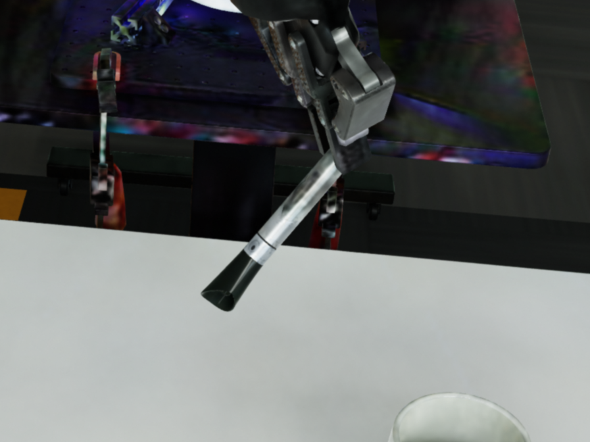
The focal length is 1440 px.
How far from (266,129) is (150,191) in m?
1.345

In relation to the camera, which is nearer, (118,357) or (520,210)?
(118,357)

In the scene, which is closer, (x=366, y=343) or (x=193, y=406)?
(x=193, y=406)

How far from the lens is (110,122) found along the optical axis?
1273mm

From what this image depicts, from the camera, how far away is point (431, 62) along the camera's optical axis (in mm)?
1416

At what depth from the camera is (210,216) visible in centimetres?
141.6

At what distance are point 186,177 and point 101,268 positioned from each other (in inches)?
53.06

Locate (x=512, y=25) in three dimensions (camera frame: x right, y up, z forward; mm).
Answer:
(226, 204, 1503)

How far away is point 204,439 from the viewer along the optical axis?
3.338 feet

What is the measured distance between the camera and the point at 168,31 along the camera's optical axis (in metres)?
1.367

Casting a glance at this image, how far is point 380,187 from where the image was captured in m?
2.543

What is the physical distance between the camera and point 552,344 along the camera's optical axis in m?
1.147

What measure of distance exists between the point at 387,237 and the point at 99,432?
157.3 cm

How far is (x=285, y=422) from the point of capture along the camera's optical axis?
1.040 m

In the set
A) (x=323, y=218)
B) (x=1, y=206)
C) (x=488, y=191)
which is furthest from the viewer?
(x=488, y=191)

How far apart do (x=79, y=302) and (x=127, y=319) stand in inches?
1.71

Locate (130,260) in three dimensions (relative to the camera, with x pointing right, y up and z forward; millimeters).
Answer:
(-135, -33, 1185)
